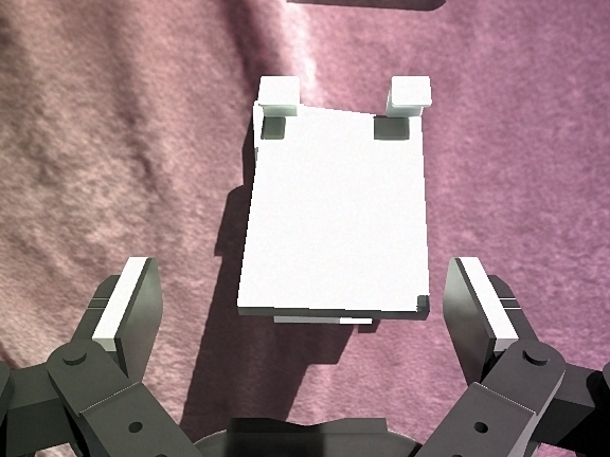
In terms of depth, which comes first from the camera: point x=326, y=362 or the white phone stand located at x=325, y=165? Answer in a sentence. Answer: The white phone stand located at x=325, y=165 is closer.
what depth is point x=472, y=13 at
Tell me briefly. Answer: Close to 219 mm.
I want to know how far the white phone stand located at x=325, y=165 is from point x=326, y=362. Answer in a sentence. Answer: They're about 144 mm apart.
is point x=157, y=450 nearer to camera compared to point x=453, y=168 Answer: yes
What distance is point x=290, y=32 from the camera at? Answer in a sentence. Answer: The depth is 223 mm.
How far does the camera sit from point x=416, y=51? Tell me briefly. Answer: About 227 mm from the camera.
